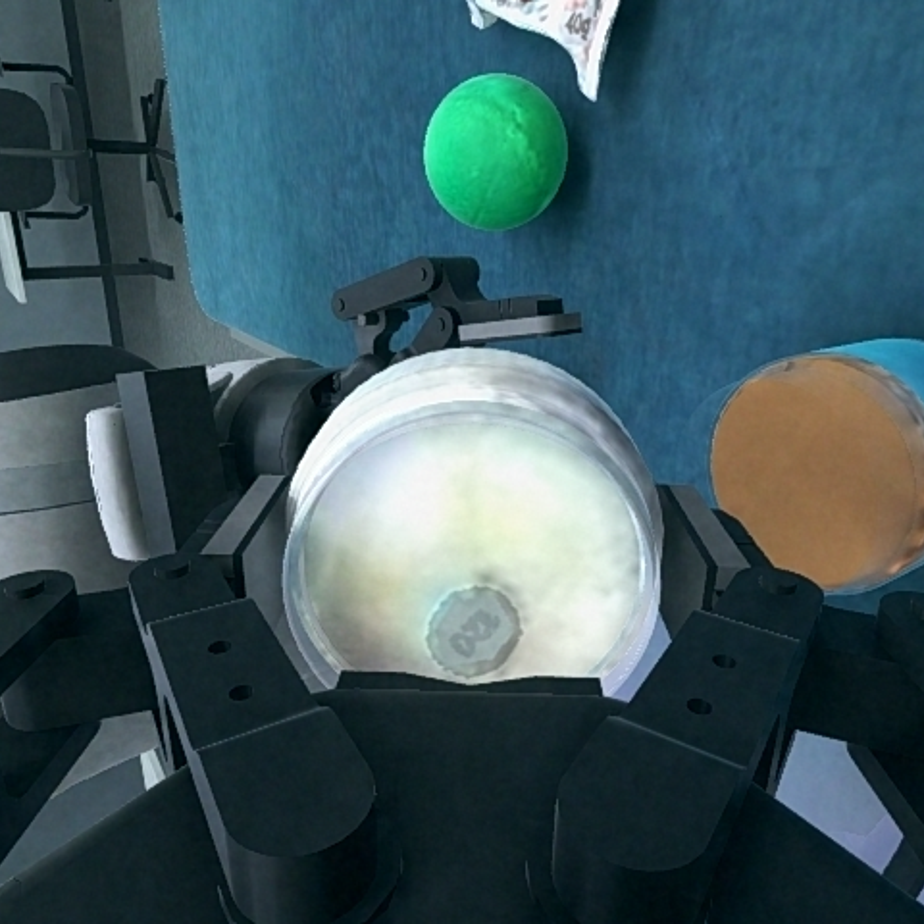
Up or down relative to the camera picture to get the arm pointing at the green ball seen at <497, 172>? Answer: up
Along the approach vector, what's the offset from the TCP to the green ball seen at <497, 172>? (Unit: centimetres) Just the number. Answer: 18.2
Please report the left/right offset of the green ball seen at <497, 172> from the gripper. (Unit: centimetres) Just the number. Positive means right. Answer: 0.7
